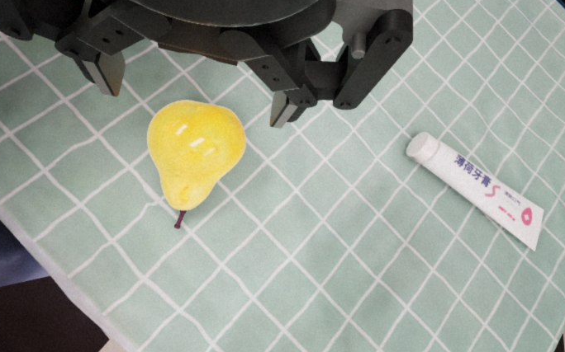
**The yellow pear at 185,154 is further than point 301,109 by how much? Answer in centimetres. Round it.**
6

**the depth at the white toothpaste tube at 505,207? Answer in centimetres. Round it.**
35

**Which one is less deep in the scene, point 185,50 or point 141,260?**
point 185,50

**Between the yellow pear at 185,154 and the white toothpaste tube at 505,207, what's the distance? Answer in centimetres. Round it.**
34

